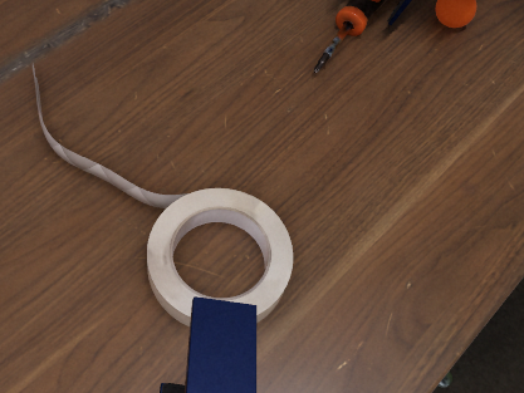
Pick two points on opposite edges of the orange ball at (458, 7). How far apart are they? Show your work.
Physical span ≈ 4.0 cm
Endpoints: (436, 7), (476, 7)
Apparent span = 476 - 436 = 40 px
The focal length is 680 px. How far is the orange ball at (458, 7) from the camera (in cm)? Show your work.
Depth = focal length · physical span / apparent span = 680 · 4.0 / 40 = 68.0 cm
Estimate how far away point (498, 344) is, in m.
1.456
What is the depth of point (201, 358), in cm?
26.0
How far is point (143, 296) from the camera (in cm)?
53.9
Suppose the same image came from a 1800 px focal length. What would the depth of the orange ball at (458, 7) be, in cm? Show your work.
Depth = focal length · physical span / apparent span = 1800 · 4.0 / 40 = 180.0 cm
